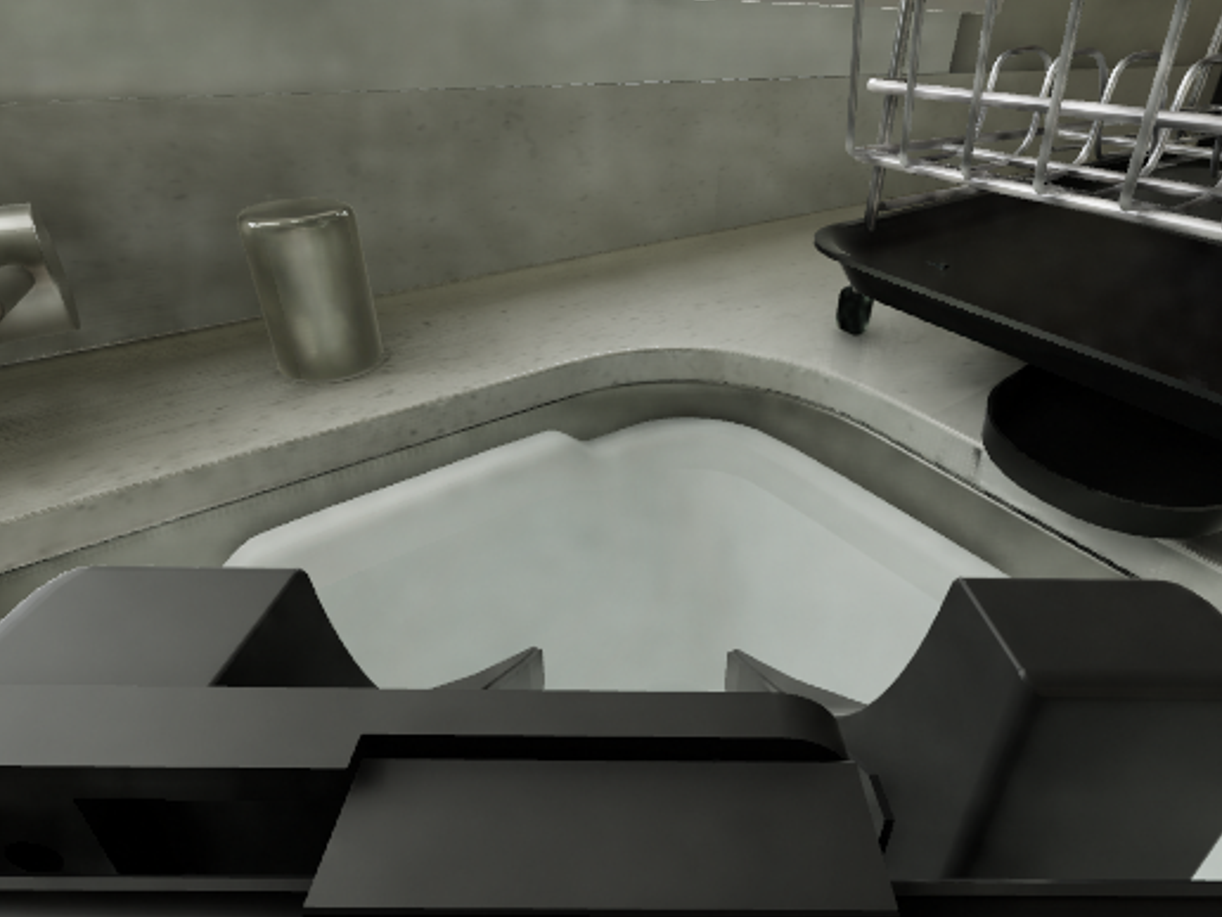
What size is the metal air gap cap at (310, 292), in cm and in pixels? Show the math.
Real span ≈ 7.4 cm
Edge pixels: (292, 199), (328, 378)
Span in the image = √((328 − 292)² + (378 − 199)²) = 183 px
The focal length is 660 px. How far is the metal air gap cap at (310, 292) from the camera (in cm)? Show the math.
Depth = focal length × real span / span in the image = 660 × 7.4 / 183 = 26.7 cm
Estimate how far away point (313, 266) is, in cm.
25.5
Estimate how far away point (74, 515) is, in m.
0.21
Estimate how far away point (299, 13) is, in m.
0.29
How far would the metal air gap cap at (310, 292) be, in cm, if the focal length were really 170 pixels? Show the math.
Depth = focal length × real span / span in the image = 170 × 7.4 / 183 = 6.9 cm
